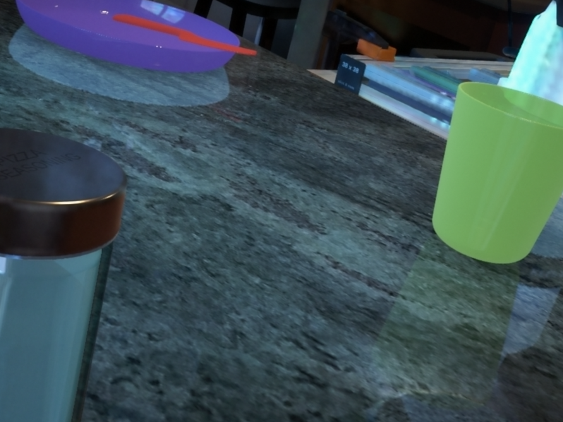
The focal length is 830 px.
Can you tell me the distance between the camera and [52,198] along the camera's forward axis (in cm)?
17.7

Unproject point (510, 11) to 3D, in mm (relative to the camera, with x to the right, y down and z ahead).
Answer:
(384, -336, 1383)

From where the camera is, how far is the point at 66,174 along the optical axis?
0.19m

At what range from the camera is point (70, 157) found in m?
0.20

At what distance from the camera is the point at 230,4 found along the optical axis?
2647mm

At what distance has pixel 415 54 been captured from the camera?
1.10 meters

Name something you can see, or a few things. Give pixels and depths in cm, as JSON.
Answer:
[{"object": "bar stool", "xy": [248, 4], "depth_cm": 269.2}, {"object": "yellow green cup", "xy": [491, 178], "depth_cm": 42.3}, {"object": "red knife", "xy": [160, 28], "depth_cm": 72.3}]

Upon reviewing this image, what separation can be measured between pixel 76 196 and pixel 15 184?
0.041ft

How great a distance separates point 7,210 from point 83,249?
1.9 cm

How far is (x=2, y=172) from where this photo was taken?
183 mm

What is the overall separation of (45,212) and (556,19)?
70.1 cm

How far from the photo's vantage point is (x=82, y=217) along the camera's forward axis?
0.590 feet

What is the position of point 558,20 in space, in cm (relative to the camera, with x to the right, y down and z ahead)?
(26.1, -17.9, 77.3)

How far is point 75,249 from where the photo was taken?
0.598ft
